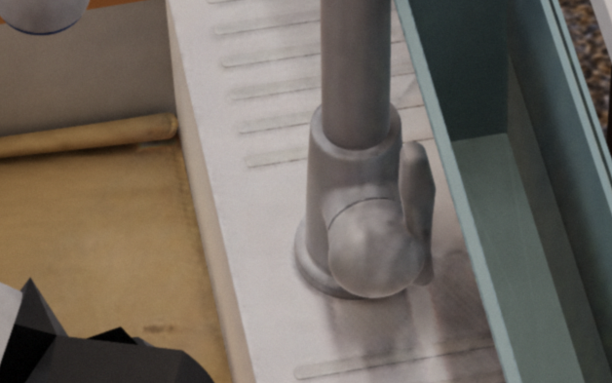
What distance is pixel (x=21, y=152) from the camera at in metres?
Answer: approx. 1.45 m
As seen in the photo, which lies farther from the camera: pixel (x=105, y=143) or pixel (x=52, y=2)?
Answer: pixel (x=105, y=143)
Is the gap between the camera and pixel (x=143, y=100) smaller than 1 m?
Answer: nope
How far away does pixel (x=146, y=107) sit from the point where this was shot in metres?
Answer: approx. 1.45 m
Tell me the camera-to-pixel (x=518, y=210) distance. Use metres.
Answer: approx. 1.24 m
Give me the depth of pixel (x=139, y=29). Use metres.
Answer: approx. 1.42 m
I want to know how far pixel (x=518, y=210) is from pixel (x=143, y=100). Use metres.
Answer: approx. 0.26 m
